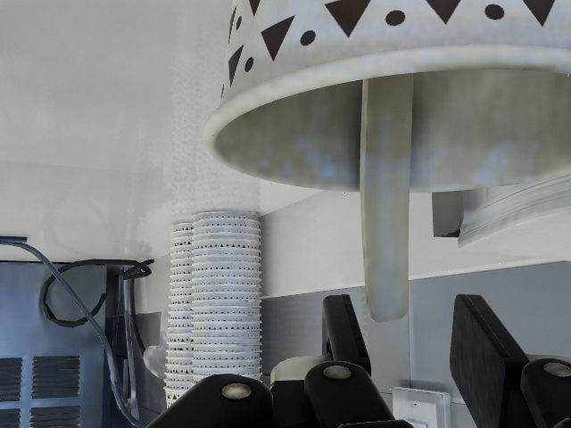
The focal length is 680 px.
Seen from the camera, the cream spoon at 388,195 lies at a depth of 0.170 meters.
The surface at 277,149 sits 0.164 meters from the camera.
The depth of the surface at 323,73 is 0.098 meters.
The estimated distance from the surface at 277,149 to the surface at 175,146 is 0.402 meters.
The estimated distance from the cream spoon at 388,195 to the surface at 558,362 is 0.060 meters.
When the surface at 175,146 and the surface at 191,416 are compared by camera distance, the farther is the surface at 175,146.
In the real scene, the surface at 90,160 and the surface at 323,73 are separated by 0.531 meters, point to point.
